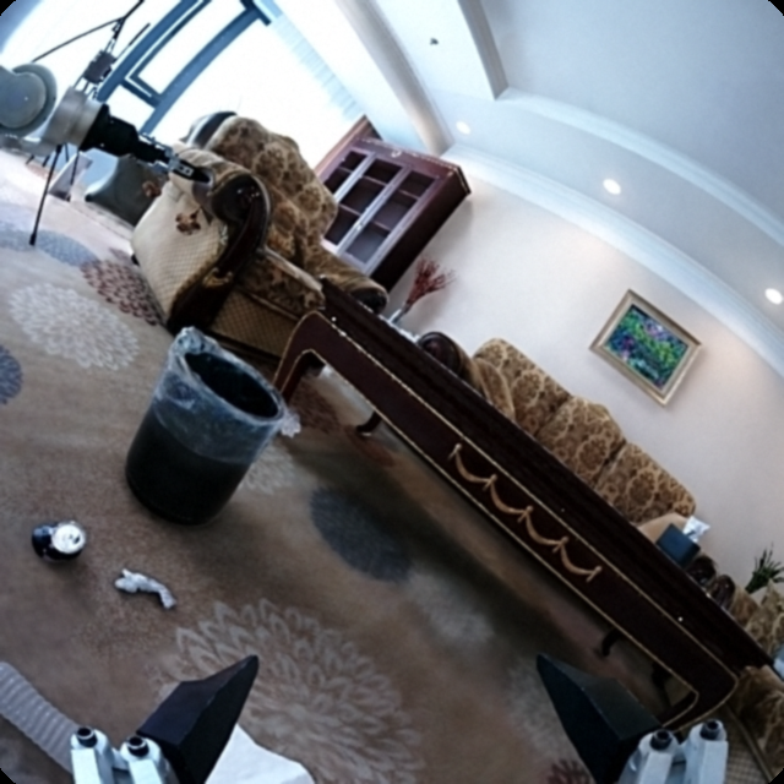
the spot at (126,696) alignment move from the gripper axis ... 0.32 meters to the left / 0.25 meters down.
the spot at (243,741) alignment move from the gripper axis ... 0.19 meters to the left / 0.33 meters down.
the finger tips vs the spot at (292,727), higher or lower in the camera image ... Higher.
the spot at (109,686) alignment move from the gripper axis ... 0.34 meters to the left / 0.23 meters down.
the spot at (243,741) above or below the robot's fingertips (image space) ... Below.
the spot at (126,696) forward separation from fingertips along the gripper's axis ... 0.17 meters.
